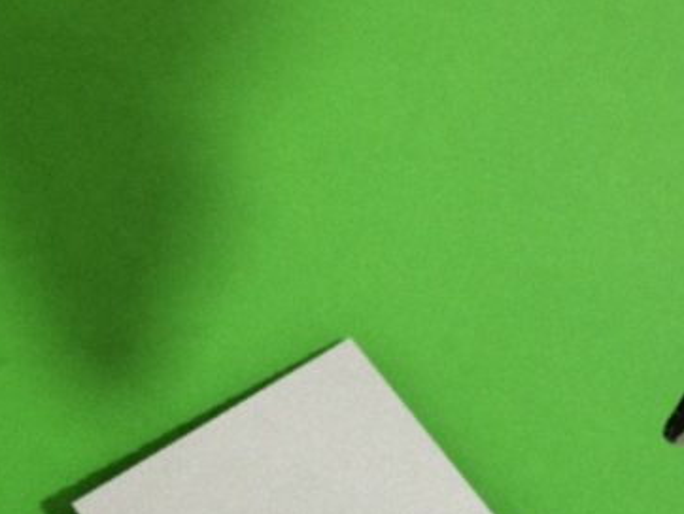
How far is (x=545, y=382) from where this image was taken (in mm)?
621

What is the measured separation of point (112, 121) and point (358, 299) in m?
0.047

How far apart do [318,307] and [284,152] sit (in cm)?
2.6

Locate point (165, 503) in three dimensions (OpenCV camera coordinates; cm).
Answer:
(-2.4, 3.4, 60.6)

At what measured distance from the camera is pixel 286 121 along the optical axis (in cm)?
64.2

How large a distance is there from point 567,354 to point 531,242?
0.019m

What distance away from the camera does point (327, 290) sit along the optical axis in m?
0.628

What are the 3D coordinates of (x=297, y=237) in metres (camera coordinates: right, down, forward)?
(-0.006, -0.003, 0.632)

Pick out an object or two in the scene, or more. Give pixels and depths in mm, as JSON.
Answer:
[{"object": "paper label", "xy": [339, 484], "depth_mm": 609}]

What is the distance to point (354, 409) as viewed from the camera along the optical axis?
615mm

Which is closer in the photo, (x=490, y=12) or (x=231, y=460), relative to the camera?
(x=231, y=460)

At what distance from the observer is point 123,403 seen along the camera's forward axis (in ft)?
2.032

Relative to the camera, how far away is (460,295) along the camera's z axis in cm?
62.8

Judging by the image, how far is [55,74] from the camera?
0.646 meters

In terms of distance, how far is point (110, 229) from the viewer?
633 mm

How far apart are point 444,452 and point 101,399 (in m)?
0.049
